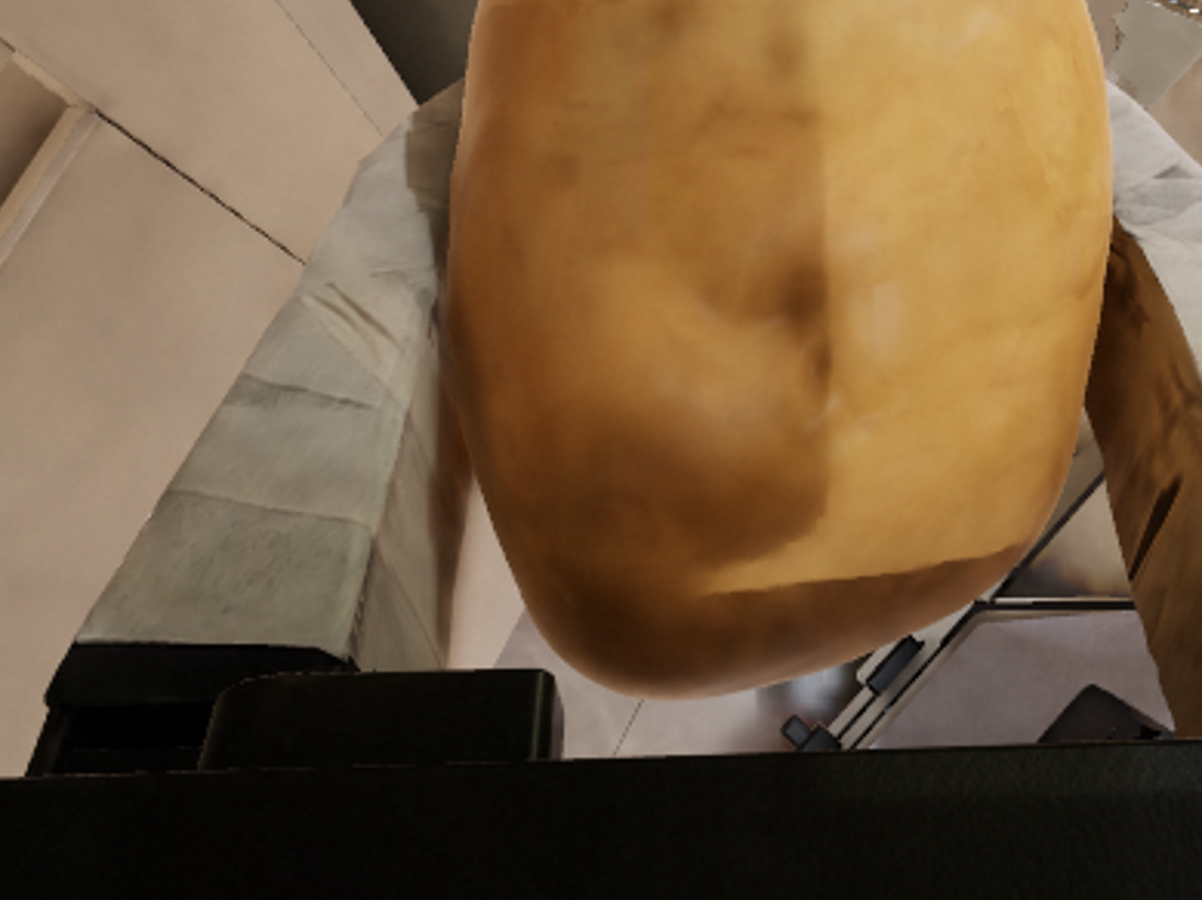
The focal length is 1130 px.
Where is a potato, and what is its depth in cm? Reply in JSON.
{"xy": [839, 303], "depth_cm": 7.9}
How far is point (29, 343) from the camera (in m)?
0.257
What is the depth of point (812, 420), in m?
0.080
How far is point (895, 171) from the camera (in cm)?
7.9
